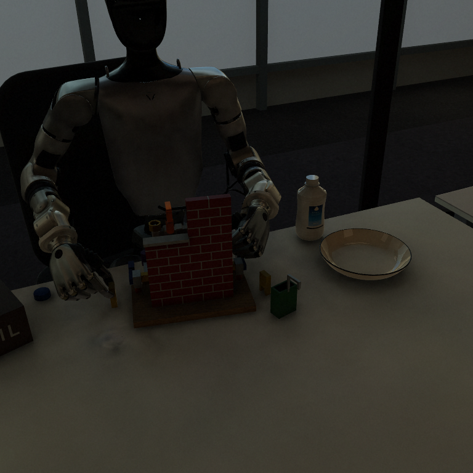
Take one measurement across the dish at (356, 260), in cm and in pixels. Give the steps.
Actual span ≈ 18.1 cm
Opposite edges: (320, 254), (411, 254)
Span in the image = 411 − 320 = 91 px
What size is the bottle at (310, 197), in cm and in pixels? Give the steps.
Actual span ≈ 14.6 cm
Opposite edges: (309, 240), (312, 174)
Span in the image = √((312 − 309)² + (240 − 174)²) = 66 px
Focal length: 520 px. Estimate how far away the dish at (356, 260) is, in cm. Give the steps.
Depth = focal length × actual span ÷ span in the image = 520 × 18.1 ÷ 91 = 103.4 cm
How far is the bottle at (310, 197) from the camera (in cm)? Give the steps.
Depth = focal length × actual span ÷ span in the image = 520 × 14.6 ÷ 66 = 115.0 cm
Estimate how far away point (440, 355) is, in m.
0.846
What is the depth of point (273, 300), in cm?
92.9
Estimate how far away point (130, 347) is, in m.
0.877
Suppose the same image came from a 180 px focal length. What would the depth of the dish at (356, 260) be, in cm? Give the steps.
Depth = focal length × actual span ÷ span in the image = 180 × 18.1 ÷ 91 = 35.8 cm
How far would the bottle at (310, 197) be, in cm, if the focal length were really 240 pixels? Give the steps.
Depth = focal length × actual span ÷ span in the image = 240 × 14.6 ÷ 66 = 53.1 cm
